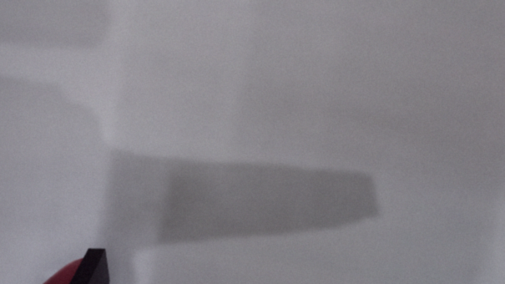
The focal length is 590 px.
Work out where to send the fingers, relative to themselves, to reach pixel (192,147). (Unit: inches) Answer in JSON. Use signs: + is right and up and forward.
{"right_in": 0.1, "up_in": 0.3, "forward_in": 1.3}
Do we move right or left to line up with pixel (87,93)? Answer in JSON.
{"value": "left"}
Looking at this frame, how far are the fingertips from pixel (175,97) (inches)? Answer in JSON.
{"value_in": 1.7}
What's the image-vertical offset of pixel (87,93) from the gripper's line in the wrist camera (inches)? Answer in JSON. Positive means up.
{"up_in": 0.8}
